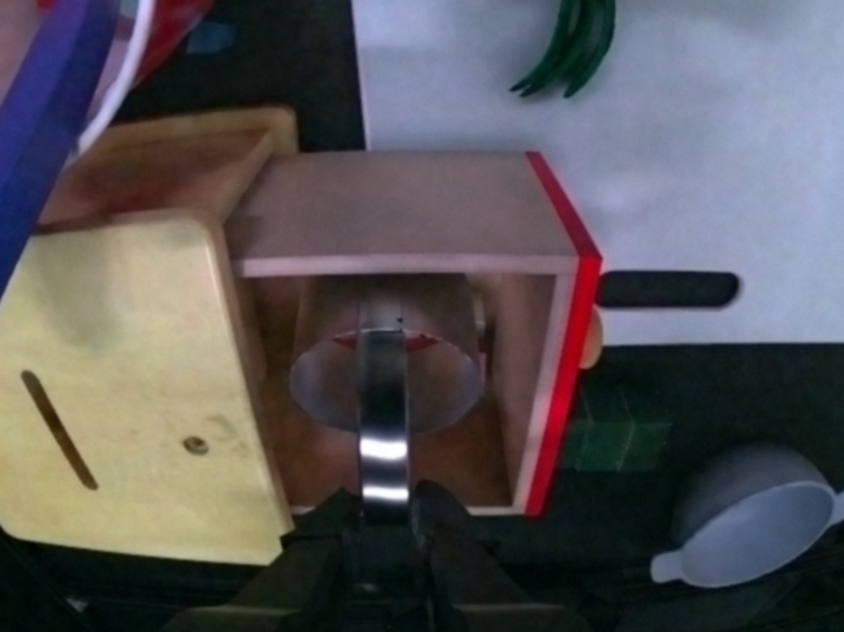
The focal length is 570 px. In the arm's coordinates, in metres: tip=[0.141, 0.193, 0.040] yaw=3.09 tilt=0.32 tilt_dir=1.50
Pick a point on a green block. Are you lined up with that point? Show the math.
Green block: pixel (604, 420)
Spot straight below the gripper: (399, 275)
Offset right in the image ≈ 0.100 m
Offset up in the image ≈ -0.067 m
Image right, in the arm's axes = (cos(yaw), sin(yaw)) = (cos(3.09), sin(3.09)) = (-0.999, 0.052)
Image up, in the arm's axes = (-sin(yaw), cos(yaw)) = (-0.052, -0.999)
Move = offset right × image right + offset up × image up = 0.100 × (-0.999, 0.052) + (-0.067) × (-0.052, -0.999) = (-0.096, 0.072) m
New position = tip + move = (0.141, 0.193) + (-0.096, 0.072) = (0.045, 0.265) m
Length of the move = √((-0.096)² + 0.072²) = 0.120 m
Lined up (within 0.02 m)? 0.120 ≥ 0.02, so no
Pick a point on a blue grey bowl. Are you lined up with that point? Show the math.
Blue grey bowl: pixel (772, 487)
Spot straight below the gripper: (399, 275)
Offset right in the image ≈ 0.214 m
Offset up in the image ≈ -0.108 m
Image right, in the arm's axes = (cos(yaw), sin(yaw)) = (cos(3.09), sin(3.09)) = (-0.999, 0.052)
Image up, in the arm's axes = (-sin(yaw), cos(yaw)) = (-0.052, -0.999)
Move = offset right × image right + offset up × image up = 0.214 × (-0.999, 0.052) + (-0.108) × (-0.052, -0.999) = (-0.208, 0.119) m
New position = tip + move = (0.141, 0.193) + (-0.208, 0.119) = (-0.067, 0.312) m
Length of the move = √((-0.208)² + 0.119²) = 0.240 m
Lined up (within 0.02 m)? 0.240 ≥ 0.02, so no
